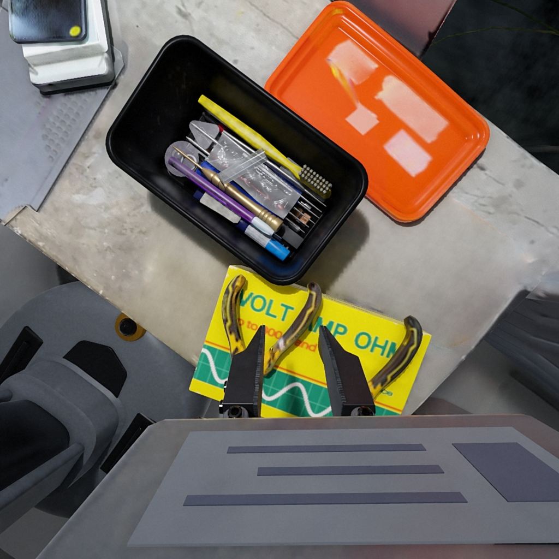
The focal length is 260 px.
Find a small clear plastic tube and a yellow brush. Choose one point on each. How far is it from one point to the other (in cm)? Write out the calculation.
Small clear plastic tube: at (241, 165), depth ≈ 21.6 cm
Yellow brush: at (254, 136), depth ≈ 23.6 cm
Gap across the image ≈ 3.6 cm
Depth gap = 23.6 - 21.6 = 2.0 cm
Distance = √(gap across the image² + depth gap²) = √(3.6² + 2.0²) = 4.1 cm
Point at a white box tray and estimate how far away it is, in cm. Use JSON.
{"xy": [94, 16], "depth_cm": 24.1}
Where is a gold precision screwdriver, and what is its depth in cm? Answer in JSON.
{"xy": [255, 211], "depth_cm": 23.6}
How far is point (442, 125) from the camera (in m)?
0.247
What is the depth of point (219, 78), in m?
0.213
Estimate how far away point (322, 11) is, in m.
0.239
